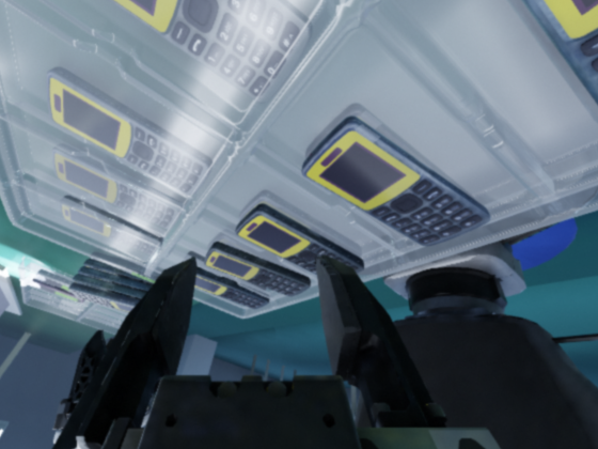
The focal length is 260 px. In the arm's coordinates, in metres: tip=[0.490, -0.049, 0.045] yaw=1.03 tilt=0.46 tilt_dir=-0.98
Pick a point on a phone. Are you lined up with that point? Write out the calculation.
Phone: at (387, 187)
Spot straight below the gripper: (280, 167)
Error right in the image ≈ 0.069 m
Error up in the image ≈ 0.000 m
Image right, in the arm's axes = (cos(yaw), sin(yaw)) = (cos(1.03), sin(1.03)) = (0.515, 0.857)
Image up, in the arm's axes = (-sin(yaw), cos(yaw)) = (-0.857, 0.515)
Move = error right · image right + error up · image up = 0.069 · (0.515, 0.857) + 0.000 · (-0.857, 0.515) = (0.036, 0.059) m
New position = tip + move = (0.490, -0.049) + (0.036, 0.059) = (0.526, 0.010) m
Length of the move = √(0.036² + 0.059²) = 0.069 m
Lined up (within 0.02 m)? 0.069 ≥ 0.02, so no
